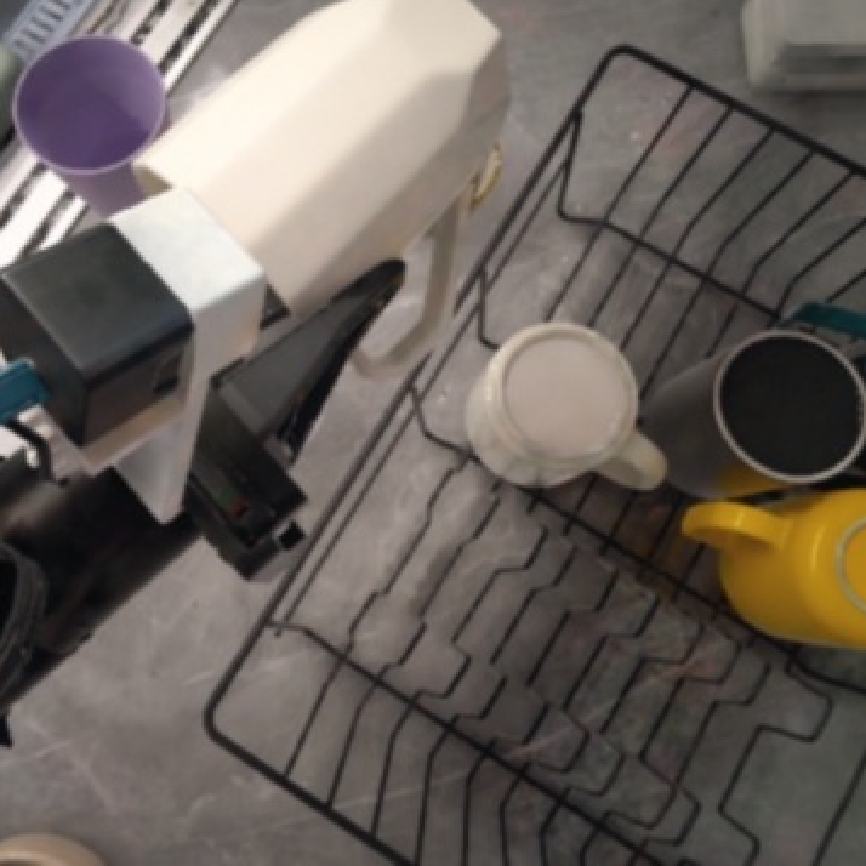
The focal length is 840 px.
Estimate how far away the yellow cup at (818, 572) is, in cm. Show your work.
Physical span ≈ 8.1 cm
Opposite edges: (818, 492), (818, 645)
Apparent span = 645 - 492 = 153 px
Depth = focal length × physical span / apparent span = 840 × 8.1 / 153 = 44.5 cm
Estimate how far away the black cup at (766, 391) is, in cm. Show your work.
Physical span ≈ 8.4 cm
Opposite edges: (764, 329), (771, 489)
Apparent span = √((771 - 764)² + (489 - 329)²) = 160 px
Depth = focal length × physical span / apparent span = 840 × 8.4 / 160 = 44.1 cm
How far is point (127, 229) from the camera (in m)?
0.166
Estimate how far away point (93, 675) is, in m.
0.534
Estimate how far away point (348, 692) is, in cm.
52.9
